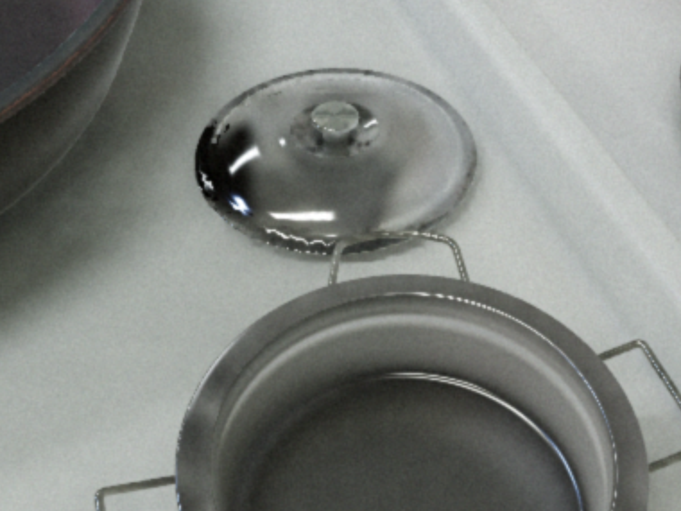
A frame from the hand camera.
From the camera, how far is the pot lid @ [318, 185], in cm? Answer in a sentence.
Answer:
The pot lid @ [318, 185] has a depth from the camera of 30 cm.
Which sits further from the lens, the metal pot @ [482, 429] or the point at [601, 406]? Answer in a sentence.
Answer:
In this photo, of the point at [601, 406] and the metal pot @ [482, 429], the more distant one is the metal pot @ [482, 429].
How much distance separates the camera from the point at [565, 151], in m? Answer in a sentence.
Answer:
The depth of the point at [565, 151] is 0.29 m.
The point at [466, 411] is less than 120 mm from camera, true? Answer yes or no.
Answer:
No
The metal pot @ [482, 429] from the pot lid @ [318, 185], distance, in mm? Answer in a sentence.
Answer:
The real-world distance between the metal pot @ [482, 429] and the pot lid @ [318, 185] is approximately 101 mm.
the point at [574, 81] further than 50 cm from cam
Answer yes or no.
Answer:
No
